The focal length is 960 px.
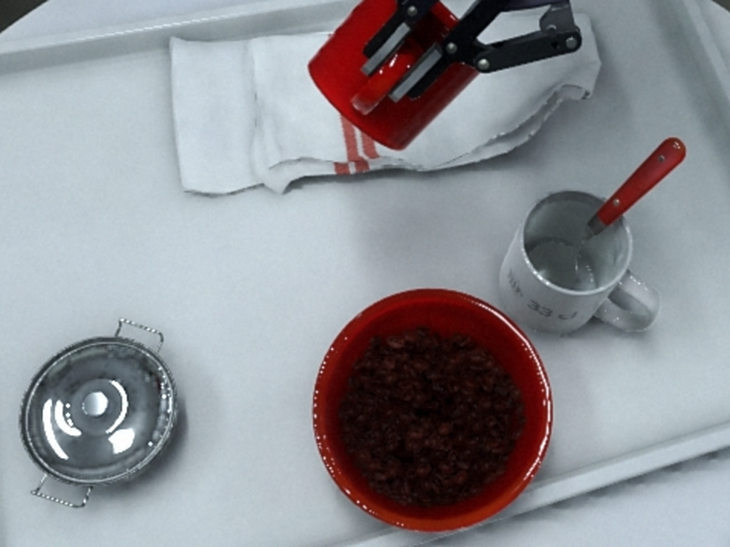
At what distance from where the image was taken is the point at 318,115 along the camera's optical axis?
784mm

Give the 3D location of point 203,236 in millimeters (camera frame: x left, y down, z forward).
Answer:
(121, -30, 756)

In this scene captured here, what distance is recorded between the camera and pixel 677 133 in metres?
0.796

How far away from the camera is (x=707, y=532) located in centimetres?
69.1

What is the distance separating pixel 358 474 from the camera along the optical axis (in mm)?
667

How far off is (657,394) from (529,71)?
29.0 centimetres

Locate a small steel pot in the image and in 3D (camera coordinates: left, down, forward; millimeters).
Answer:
(112, 338), at (170, 42, 688)

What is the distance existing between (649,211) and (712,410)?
167 millimetres

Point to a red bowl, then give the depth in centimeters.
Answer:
(347,346), 67.6 centimeters

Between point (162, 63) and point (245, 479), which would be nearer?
point (245, 479)

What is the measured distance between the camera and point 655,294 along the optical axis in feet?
2.187

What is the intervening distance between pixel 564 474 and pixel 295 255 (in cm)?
25.8

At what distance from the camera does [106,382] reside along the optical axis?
0.670 m

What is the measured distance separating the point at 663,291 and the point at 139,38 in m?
0.470

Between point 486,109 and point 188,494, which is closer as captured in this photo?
point 188,494

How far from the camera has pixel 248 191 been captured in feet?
2.527

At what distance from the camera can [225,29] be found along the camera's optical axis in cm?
80.7

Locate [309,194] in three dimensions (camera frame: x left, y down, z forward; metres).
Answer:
(0.043, -0.063, 0.770)
